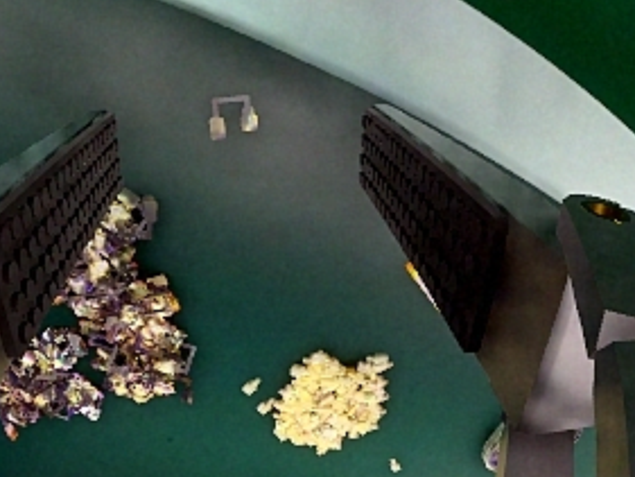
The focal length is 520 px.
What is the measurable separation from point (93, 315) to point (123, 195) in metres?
0.05

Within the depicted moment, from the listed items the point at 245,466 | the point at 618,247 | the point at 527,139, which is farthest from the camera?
the point at 245,466

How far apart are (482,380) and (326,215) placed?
4.23 inches

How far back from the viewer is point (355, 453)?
0.23 m

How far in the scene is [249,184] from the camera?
0.17 metres

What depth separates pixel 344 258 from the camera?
185 mm

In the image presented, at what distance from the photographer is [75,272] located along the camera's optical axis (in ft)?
0.55

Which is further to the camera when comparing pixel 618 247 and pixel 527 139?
pixel 527 139

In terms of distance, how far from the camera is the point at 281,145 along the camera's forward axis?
0.17m

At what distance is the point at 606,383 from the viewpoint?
28 millimetres

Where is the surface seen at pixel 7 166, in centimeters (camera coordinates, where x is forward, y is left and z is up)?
(7.4, 5.0, 1.3)

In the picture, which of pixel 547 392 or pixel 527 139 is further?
pixel 527 139

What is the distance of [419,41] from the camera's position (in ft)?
0.52

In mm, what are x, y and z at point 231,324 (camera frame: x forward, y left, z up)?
(190, 32, -32)

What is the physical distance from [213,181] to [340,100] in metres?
0.05

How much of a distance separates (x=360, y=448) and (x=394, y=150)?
0.555ft

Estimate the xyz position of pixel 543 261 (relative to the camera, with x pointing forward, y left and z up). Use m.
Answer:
(0.054, -0.025, -0.002)

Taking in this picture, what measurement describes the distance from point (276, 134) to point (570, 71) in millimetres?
122

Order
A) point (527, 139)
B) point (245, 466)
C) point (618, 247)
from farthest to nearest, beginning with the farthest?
point (245, 466)
point (527, 139)
point (618, 247)

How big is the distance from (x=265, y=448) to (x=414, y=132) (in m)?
0.17

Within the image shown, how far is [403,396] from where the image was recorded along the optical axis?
0.710 ft

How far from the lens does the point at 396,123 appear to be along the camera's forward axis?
0.11 meters

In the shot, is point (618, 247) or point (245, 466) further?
point (245, 466)
